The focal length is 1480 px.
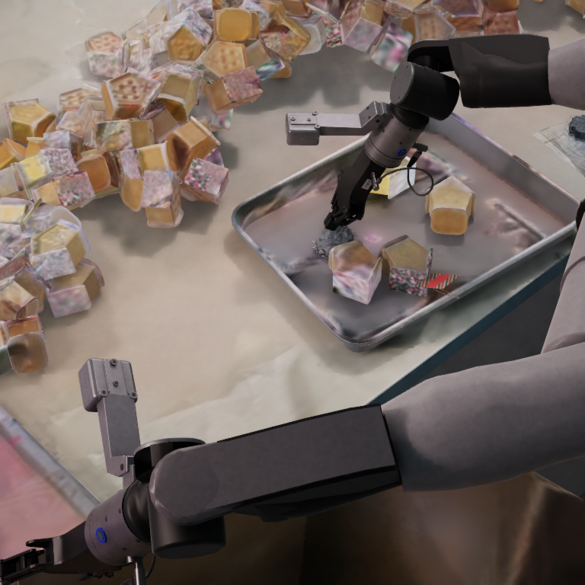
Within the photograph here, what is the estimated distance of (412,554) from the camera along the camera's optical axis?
169.7cm

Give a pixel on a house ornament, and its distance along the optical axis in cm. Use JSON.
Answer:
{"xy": [415, 278], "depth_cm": 199.4}

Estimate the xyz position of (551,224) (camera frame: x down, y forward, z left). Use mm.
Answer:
(-98, 2116, -372)

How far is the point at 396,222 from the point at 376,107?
0.732ft

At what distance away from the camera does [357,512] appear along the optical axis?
1698 mm

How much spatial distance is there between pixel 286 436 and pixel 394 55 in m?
1.312

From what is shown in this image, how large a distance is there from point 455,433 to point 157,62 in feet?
4.231

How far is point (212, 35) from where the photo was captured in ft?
7.414

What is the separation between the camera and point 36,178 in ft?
6.828

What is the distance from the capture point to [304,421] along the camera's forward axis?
1.131 meters

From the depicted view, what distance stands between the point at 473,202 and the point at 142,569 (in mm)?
1028

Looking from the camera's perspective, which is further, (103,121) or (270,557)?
(103,121)

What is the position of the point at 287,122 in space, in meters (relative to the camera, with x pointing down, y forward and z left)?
(-0.227, 1.966, 0.007)

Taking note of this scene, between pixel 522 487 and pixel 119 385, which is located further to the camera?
pixel 522 487

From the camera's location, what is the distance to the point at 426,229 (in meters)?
2.113

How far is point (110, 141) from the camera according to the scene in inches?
83.40

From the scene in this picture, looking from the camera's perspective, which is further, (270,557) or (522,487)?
(270,557)

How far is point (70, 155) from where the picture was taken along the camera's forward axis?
2.121 meters
